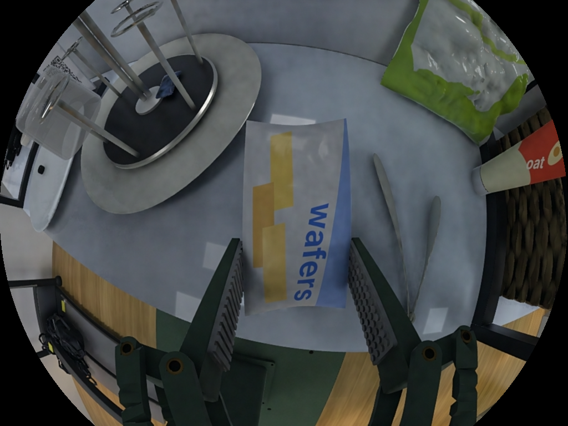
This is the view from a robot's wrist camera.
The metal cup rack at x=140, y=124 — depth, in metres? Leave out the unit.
0.167
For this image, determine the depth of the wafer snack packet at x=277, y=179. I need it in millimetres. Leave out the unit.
101
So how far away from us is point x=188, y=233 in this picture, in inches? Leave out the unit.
6.8
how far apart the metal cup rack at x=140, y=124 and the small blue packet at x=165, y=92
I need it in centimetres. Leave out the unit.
4.7
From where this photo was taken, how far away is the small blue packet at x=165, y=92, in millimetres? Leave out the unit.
164
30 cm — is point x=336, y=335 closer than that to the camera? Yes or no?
Yes
